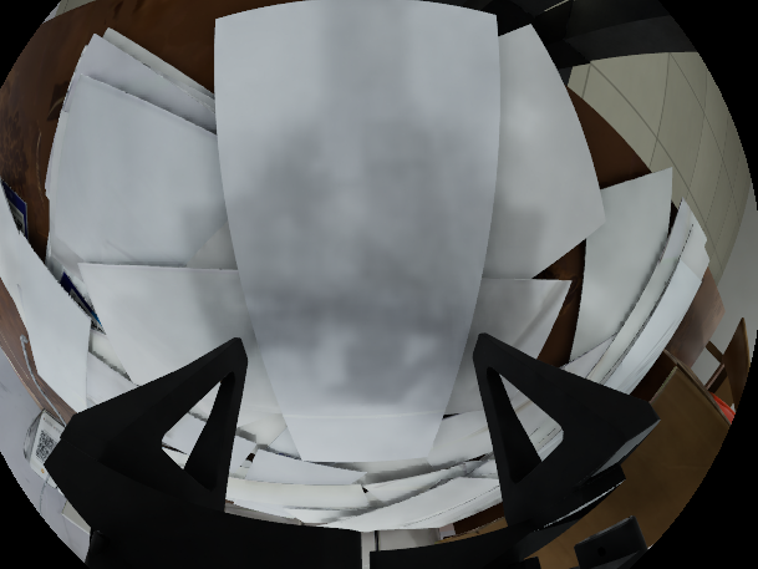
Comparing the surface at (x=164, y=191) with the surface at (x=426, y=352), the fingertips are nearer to the surface at (x=426, y=352).
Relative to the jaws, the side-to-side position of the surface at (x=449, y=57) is 29 mm right.
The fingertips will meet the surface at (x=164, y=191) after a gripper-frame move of 80 mm left, 66 mm up and 15 mm forward.
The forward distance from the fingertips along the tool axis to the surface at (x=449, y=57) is 9 mm.
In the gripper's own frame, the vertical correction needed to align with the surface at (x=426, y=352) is 11 mm down.
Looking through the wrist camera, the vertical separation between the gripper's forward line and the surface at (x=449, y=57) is 109 mm up.
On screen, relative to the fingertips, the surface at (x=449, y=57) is higher.
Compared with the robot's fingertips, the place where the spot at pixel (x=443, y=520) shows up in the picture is lower.
